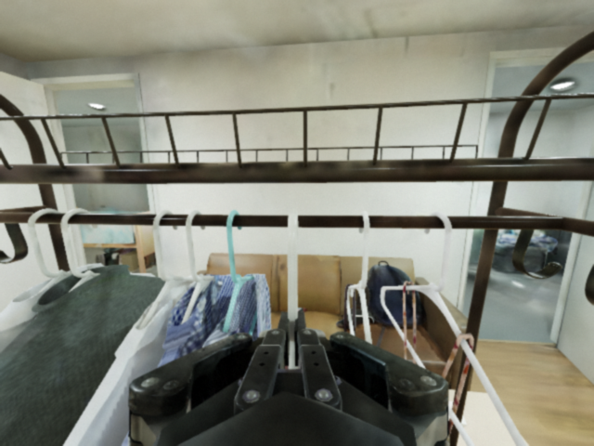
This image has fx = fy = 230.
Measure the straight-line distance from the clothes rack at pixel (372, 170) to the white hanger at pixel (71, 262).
~16.5 inches
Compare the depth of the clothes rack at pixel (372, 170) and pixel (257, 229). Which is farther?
pixel (257, 229)
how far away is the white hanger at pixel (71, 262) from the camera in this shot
~12.8 inches
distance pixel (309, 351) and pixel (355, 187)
~76.9 inches
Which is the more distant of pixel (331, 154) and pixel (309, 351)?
pixel (331, 154)
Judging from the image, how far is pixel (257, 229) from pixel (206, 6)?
~62.0 inches
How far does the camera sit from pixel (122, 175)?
~7.8 inches
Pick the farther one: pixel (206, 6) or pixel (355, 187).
pixel (355, 187)
